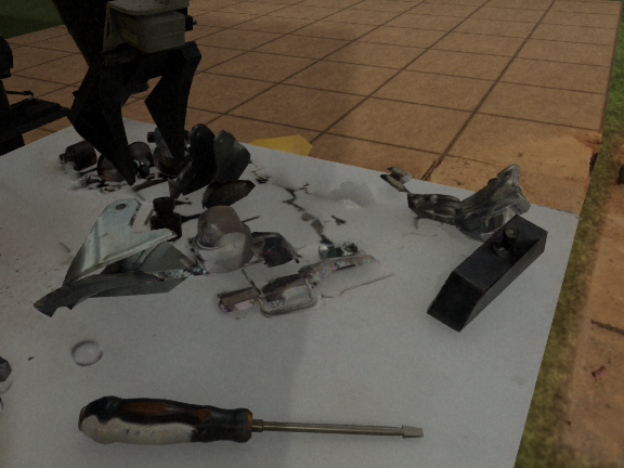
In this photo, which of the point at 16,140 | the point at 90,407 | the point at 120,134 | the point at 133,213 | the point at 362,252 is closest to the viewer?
the point at 90,407

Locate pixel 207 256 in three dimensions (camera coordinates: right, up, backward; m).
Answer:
(-0.101, -0.021, -0.507)

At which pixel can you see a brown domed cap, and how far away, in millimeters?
[218,230], 502 millimeters

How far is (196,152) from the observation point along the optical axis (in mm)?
636

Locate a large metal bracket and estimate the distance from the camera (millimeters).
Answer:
[157,264], 465 millimeters

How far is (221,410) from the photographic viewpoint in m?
0.362

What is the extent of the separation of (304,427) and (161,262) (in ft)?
0.643

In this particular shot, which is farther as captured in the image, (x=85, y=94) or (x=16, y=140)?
(x=16, y=140)

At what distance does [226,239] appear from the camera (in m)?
0.507

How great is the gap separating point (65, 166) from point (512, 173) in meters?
0.558

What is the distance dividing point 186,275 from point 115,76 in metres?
0.177

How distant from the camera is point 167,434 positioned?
0.347 metres

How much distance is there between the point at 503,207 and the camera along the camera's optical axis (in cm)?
53.9

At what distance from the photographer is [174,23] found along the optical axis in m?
0.417

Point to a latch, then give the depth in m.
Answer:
(248, 298), 0.480 m

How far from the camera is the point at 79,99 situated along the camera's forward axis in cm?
46.7

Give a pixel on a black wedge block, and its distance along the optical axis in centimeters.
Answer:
(509, 245), 46.7 centimeters

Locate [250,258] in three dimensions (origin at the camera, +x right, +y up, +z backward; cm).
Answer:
(-6.1, -2.4, -52.7)

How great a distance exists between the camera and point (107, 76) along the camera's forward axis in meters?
0.431

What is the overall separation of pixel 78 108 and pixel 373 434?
1.235ft

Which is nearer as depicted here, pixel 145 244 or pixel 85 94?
pixel 145 244
